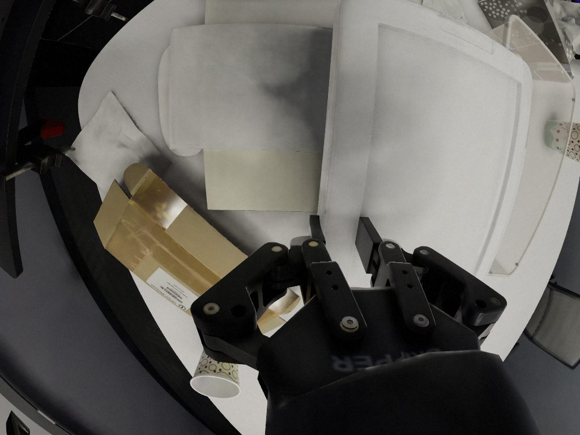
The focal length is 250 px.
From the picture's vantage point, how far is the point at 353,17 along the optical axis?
0.111 meters

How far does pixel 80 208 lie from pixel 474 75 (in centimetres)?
155.9

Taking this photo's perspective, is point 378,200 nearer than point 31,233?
Yes

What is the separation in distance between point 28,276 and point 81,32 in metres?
1.188

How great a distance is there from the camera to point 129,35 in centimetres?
22.5

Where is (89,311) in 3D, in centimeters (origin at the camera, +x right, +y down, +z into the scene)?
(-120.9, 57.0, 112.3)

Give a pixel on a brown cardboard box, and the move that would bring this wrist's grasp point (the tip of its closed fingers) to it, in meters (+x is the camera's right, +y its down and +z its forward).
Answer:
(152, 254), offset (-0.212, 0.040, 0.121)

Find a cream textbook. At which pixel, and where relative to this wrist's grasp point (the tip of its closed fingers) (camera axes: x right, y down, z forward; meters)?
(230, 190), offset (-0.101, -0.038, 0.112)

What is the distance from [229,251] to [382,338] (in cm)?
24.7

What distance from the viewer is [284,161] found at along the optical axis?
0.274 metres

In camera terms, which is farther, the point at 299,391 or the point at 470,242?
the point at 470,242

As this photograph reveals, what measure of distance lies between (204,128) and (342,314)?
243 mm

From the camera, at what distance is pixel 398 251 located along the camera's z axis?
0.399 ft

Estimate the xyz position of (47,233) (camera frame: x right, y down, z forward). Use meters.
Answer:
(-1.271, 0.085, 0.895)

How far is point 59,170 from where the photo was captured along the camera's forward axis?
37.03 inches

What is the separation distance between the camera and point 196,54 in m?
0.216

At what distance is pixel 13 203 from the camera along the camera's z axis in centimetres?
18.3

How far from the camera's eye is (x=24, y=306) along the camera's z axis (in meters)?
0.654
